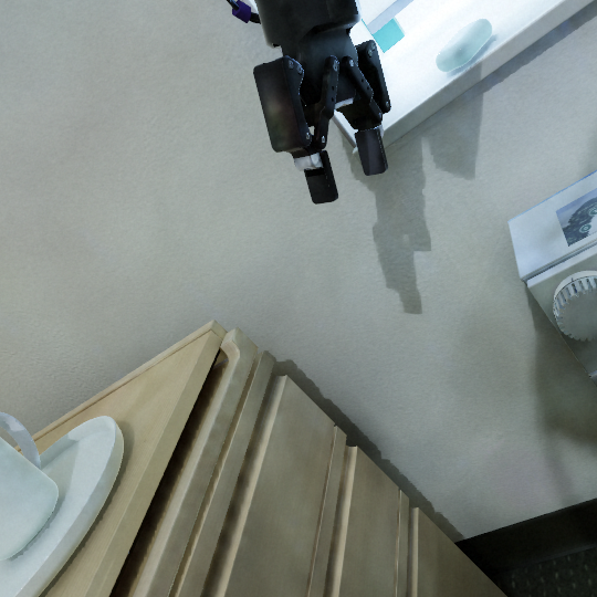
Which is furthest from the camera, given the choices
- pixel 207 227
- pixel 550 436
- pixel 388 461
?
pixel 388 461

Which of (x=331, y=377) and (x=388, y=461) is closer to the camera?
(x=331, y=377)

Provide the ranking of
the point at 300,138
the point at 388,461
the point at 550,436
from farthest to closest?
the point at 388,461, the point at 550,436, the point at 300,138

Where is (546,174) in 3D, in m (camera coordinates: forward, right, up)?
(0.629, 0.262, 0.130)

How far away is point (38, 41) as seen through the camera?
654mm

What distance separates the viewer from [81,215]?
762mm

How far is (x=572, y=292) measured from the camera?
0.514m

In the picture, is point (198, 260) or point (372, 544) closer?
point (372, 544)

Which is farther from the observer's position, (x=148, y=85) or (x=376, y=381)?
(x=376, y=381)

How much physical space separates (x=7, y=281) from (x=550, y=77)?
0.718m

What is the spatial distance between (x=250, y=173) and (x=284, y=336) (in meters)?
0.231

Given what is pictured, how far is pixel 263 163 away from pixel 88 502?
394mm

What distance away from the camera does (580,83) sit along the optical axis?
57.6 centimetres

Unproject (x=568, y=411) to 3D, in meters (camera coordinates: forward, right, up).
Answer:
(0.796, 0.371, -0.156)

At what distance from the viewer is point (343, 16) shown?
0.431m

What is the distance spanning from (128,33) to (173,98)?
0.236ft

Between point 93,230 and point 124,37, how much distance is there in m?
0.240

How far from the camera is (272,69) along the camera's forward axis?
41.4cm

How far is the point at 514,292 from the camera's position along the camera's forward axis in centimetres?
71.1

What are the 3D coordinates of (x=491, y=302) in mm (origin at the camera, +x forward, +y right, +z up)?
(725, 237, -5)

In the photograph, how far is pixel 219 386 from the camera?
2.063 ft

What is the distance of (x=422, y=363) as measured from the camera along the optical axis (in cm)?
79.4

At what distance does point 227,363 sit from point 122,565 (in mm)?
266
